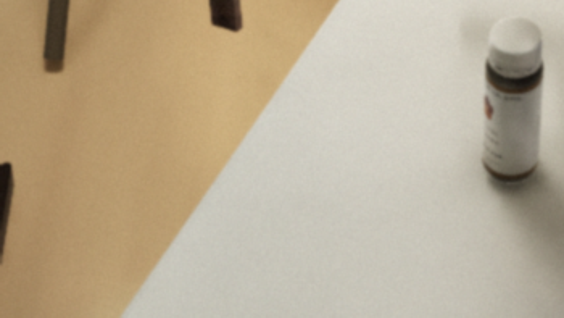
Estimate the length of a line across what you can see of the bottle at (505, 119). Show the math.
Actual span ~ 2.4 cm
Edges: (483, 118), (541, 121)
Span in pixels = sqrt((541 - 483)**2 + (121 - 118)**2) = 58 px
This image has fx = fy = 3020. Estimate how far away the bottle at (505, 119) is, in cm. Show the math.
Depth = focal length * actual span / span in pixels = 3020 * 2.4 / 58 = 125.0 cm
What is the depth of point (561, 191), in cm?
125.6
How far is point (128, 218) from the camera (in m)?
2.203
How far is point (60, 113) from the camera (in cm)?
227.4
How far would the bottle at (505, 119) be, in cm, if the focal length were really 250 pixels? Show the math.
Depth = focal length * actual span / span in pixels = 250 * 2.4 / 58 = 10.3 cm
